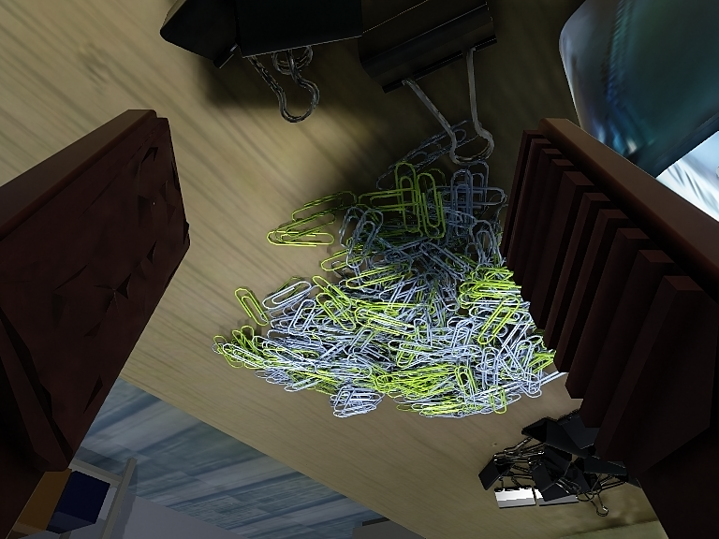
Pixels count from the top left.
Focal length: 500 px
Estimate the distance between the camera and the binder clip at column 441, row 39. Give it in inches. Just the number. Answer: 6.2
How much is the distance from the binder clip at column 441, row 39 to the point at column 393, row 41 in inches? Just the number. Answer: 0.6
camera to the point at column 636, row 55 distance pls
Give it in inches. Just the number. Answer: 4.5
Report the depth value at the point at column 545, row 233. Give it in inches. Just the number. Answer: 2.5
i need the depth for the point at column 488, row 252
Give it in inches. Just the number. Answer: 9.1
